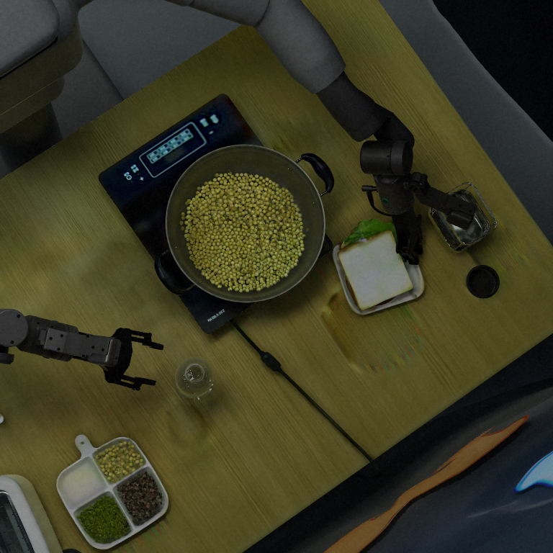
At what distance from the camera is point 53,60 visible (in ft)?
6.618

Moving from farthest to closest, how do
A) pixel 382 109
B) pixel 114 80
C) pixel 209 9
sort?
pixel 114 80 → pixel 382 109 → pixel 209 9

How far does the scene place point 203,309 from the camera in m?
2.401

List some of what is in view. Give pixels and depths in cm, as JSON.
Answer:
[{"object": "metal pot", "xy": [183, 189], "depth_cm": 237.5}, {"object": "sandwich", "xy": [361, 269], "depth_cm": 244.4}, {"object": "white divided dish", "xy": [72, 479], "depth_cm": 239.0}, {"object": "reddish-brown beans", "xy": [136, 486], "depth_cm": 238.5}]

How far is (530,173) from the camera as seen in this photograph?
331.5 centimetres

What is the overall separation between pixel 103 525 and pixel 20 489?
0.677ft

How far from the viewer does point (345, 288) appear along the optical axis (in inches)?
97.01

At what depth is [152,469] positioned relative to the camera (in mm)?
2387

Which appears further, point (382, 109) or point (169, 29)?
point (169, 29)

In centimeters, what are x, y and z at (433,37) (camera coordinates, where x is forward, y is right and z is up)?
(334.6, 38.9, 59.1)

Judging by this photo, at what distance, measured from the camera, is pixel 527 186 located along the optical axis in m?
3.310

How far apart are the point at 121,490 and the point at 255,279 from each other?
17.35 inches

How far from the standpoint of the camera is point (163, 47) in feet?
10.793

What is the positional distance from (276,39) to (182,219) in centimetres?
40.3

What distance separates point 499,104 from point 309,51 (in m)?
1.269

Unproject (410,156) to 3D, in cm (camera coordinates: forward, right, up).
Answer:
(229.0, 22.7, 20.3)

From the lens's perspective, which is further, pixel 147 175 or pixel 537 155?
pixel 537 155

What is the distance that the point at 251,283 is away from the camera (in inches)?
94.32
